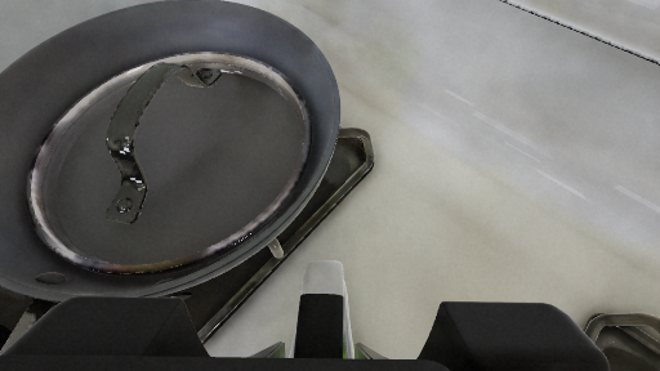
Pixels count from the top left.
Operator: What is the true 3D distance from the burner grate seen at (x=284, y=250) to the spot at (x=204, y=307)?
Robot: 6.1cm.
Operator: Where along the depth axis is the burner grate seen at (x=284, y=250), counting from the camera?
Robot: 21.3cm.
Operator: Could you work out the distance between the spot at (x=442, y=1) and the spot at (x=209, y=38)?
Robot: 17.0cm.
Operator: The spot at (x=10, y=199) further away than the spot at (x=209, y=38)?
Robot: No.
